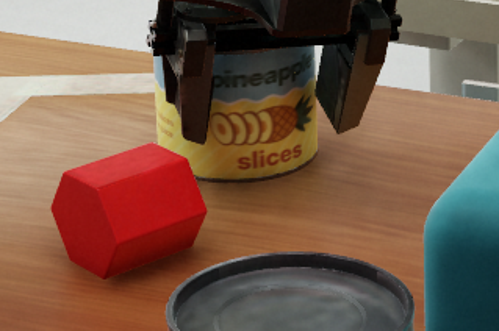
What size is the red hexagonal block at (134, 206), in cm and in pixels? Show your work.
True size ~ 5.4 cm
Opposite edges: (61, 234), (196, 183)
Size in pixels = sqrt((196 - 61)**2 + (234 - 183)**2) = 144 px
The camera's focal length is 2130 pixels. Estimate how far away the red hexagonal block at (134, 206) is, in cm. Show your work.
Depth = focal length * true size / size in pixels = 2130 * 5.4 / 144 = 79.9 cm
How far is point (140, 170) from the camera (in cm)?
77.0
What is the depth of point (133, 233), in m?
0.759
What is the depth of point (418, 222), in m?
0.801
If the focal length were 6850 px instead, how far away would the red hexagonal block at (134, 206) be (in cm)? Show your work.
Depth = focal length * true size / size in pixels = 6850 * 5.4 / 144 = 256.9 cm
